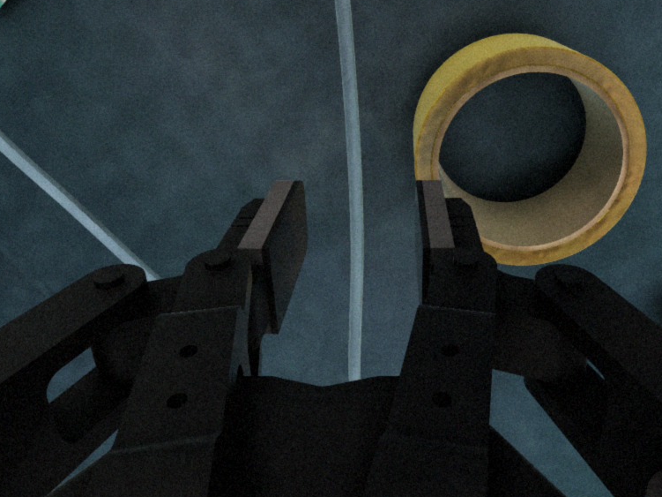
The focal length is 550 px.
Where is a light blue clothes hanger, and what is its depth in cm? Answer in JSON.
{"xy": [355, 192], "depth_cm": 17.5}
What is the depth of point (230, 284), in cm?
10.0
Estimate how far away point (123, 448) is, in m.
0.062
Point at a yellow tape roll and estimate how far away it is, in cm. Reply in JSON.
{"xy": [583, 217], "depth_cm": 25.7}
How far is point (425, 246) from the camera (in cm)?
11.3
